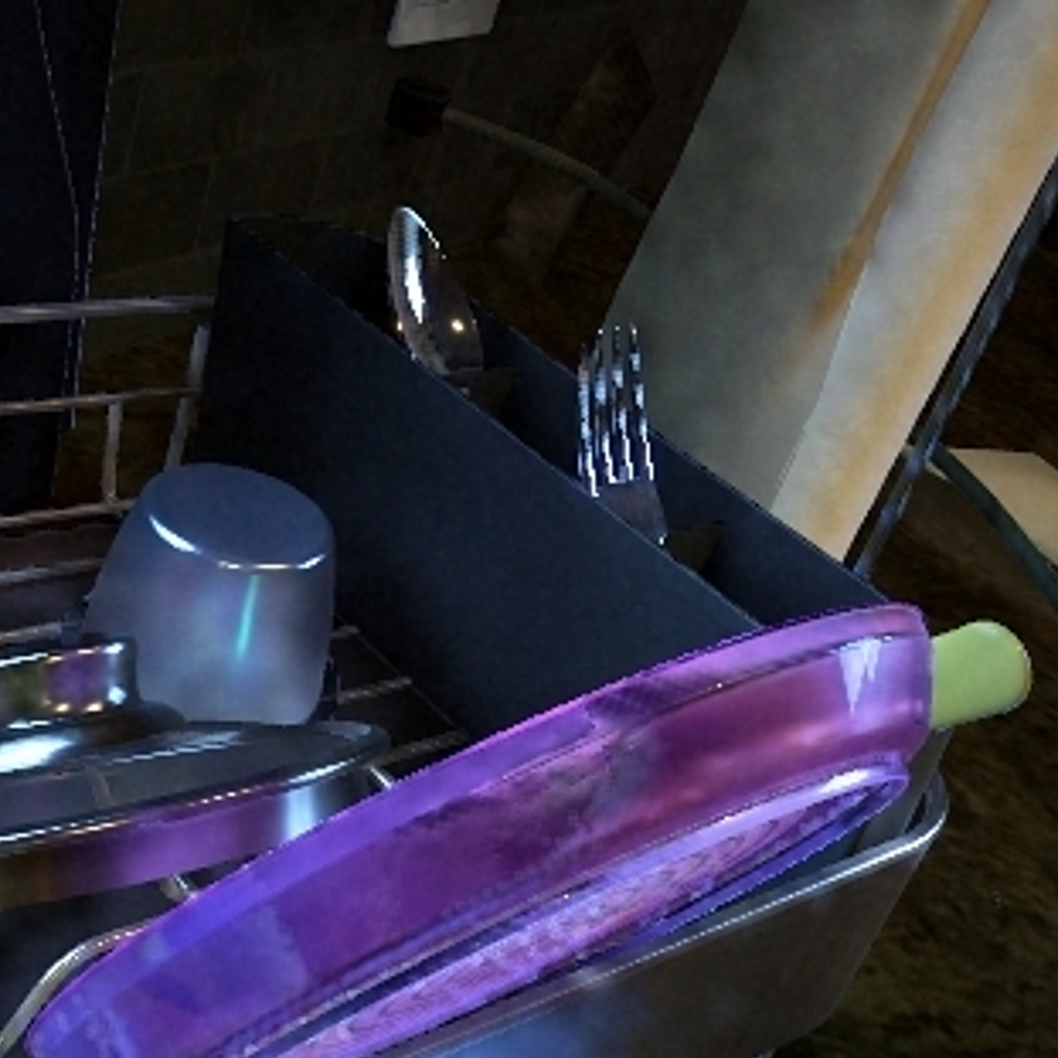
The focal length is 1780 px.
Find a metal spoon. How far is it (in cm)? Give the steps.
Position in the image: (413, 273)
Endpoints: (396, 207), (451, 374)
Apparent size = √((451 − 396)² + (374 − 207)²) = 176 px
Physical size ≈ 5.5 cm
Distance from the camera = focal length × physical size / apparent size = 1780 × 5.5 / 176 = 55.6 cm
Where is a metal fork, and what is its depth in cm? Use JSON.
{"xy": [641, 491], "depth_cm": 51.9}
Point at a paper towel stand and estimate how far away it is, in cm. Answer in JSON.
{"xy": [927, 447], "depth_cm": 73.7}
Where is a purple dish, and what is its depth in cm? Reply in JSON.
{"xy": [437, 865], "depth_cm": 25.5}
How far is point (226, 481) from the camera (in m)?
0.55
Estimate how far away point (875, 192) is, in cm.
65.3
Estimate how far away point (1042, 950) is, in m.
0.65
